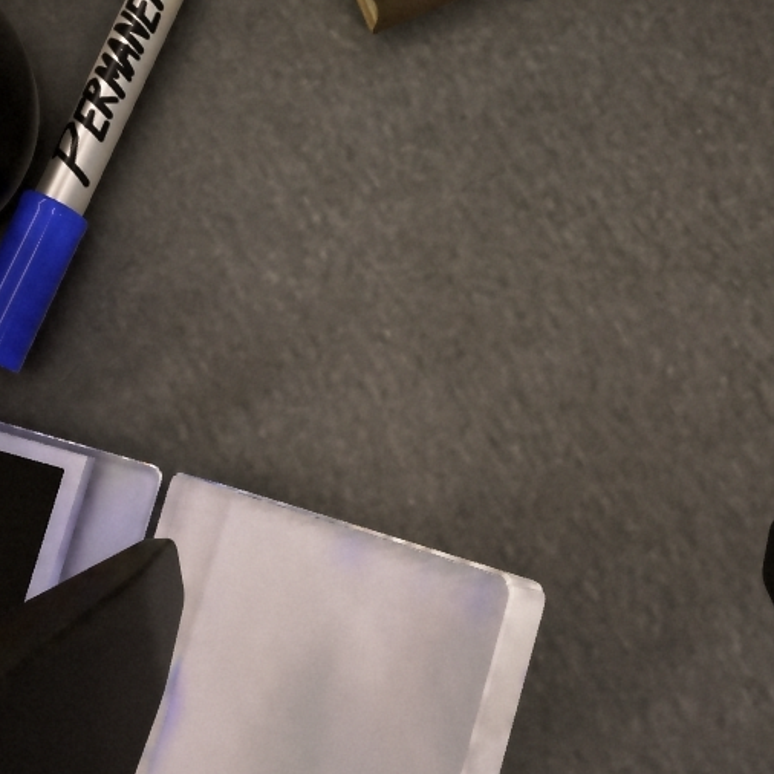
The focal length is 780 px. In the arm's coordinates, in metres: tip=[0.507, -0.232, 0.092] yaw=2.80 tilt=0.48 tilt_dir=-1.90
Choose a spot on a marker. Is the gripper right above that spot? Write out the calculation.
Marker: pixel (146, 28)
Going straight down, the gripper lands at: (443, 546)
Offset right in the image ≈ -0.072 m
Offset up in the image ≈ 0.137 m
Image right, in the arm's axes = (cos(yaw), sin(yaw)) = (cos(2.80), sin(2.80)) = (-0.942, 0.335)
Image up, in the arm's axes = (-sin(yaw), cos(yaw)) = (-0.335, -0.942)
Move = offset right · image right + offset up · image up = -0.072 · (-0.942, 0.335) + 0.137 · (-0.335, -0.942) = (0.022, -0.153) m
Target = tip + move = (0.507, -0.232) + (0.022, -0.153) = (0.529, -0.385) m
Length of the move = √(0.022² + (-0.153)²) = 0.155 m
Lined up (within 0.02 m)? 0.155 ≥ 0.02, so no
